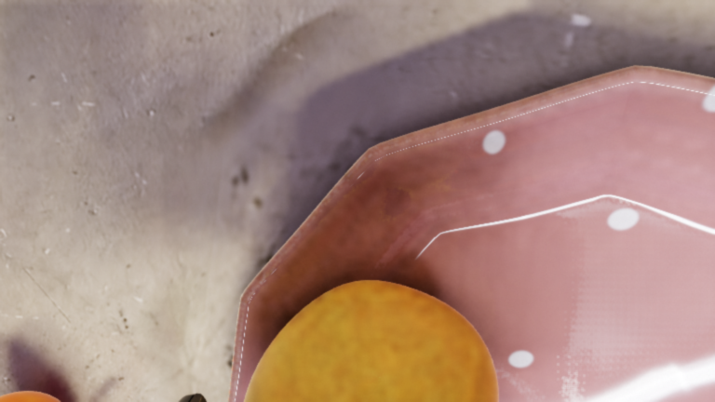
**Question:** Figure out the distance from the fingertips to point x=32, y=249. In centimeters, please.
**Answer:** 13 centimeters

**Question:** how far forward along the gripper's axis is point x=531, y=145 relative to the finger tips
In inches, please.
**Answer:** 1 inch

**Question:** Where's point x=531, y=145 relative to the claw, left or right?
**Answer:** right

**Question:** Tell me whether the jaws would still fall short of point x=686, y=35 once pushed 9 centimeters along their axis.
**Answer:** no

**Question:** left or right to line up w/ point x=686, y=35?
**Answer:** right

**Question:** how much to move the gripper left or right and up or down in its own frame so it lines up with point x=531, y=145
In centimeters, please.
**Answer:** right 4 centimeters / up 6 centimeters

